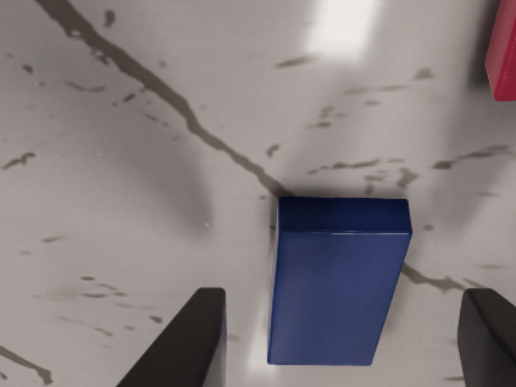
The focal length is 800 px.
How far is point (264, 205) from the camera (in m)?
0.121
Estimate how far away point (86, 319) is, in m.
0.148
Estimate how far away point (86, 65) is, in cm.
9.9
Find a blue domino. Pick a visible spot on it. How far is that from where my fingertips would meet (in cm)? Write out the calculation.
Where the fingertips would meet: at (342, 316), depth ~ 12.2 cm
Blue domino: at (320, 274), depth ~ 12.5 cm
Forward = object depth - fingertip depth = 12.5 - 12.2 = 0.3 cm
Right of the fingertips ~ -0.3 cm
Down from the fingertips ~ -0.6 cm
Straight-line distance = sqrt(forward**2 + right**2 + down**2) = sqrt(0.3**2 + (-0.3)**2 + (-0.6)**2) = 0.7 cm
